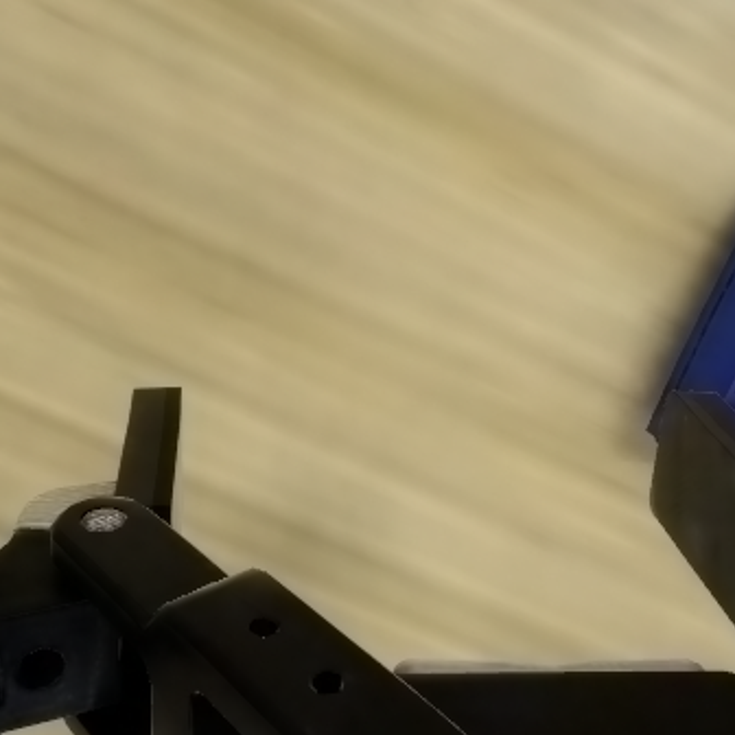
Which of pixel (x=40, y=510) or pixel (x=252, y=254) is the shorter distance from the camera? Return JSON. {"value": "pixel (x=40, y=510)"}
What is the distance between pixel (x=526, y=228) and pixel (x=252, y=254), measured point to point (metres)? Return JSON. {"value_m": 0.063}
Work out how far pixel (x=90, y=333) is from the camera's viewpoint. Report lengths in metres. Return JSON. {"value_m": 0.229}
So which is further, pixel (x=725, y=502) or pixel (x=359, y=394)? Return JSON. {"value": "pixel (x=359, y=394)"}
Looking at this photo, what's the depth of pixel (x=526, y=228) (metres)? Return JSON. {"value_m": 0.241}
